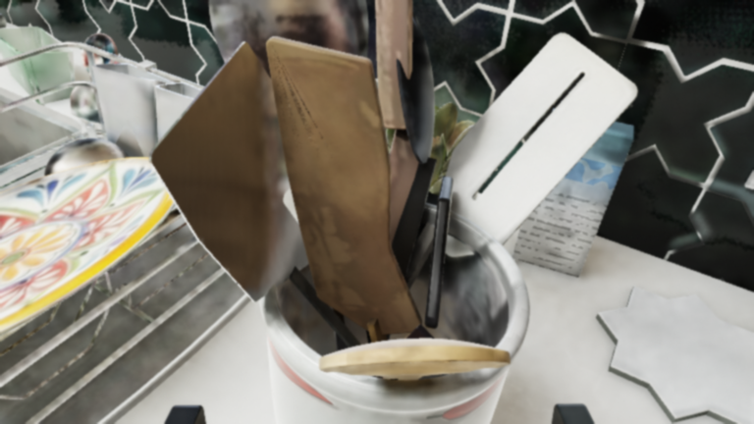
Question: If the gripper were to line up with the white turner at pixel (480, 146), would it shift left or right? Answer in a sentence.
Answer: Measured against the claw, the white turner at pixel (480, 146) lies right.

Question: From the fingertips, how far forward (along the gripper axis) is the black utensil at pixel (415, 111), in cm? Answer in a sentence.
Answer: For the fingertips to be even with the black utensil at pixel (415, 111), the arm must advance 18.0 cm.

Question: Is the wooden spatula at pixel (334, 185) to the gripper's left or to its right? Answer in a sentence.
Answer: To center on the wooden spatula at pixel (334, 185), the arm must translate left.

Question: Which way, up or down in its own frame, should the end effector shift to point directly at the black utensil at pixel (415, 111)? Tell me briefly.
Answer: It's up.

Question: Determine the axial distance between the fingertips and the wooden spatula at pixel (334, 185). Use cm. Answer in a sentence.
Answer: The wooden spatula at pixel (334, 185) lies ahead of the gripper tips, along the gripper axis, by 12.0 cm.

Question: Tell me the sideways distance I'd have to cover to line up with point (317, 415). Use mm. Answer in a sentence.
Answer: Seen from the wrist camera, point (317, 415) is offset from the fingertips by 29 mm left.

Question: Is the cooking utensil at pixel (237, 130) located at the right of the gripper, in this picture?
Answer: Nope

